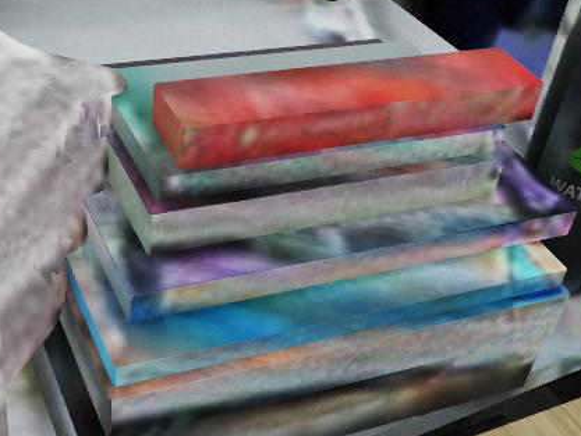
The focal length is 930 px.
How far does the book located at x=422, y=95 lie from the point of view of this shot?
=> 50.4 cm
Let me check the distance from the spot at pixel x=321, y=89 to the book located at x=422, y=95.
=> 5.5 cm
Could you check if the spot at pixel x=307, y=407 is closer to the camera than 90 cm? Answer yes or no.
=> yes
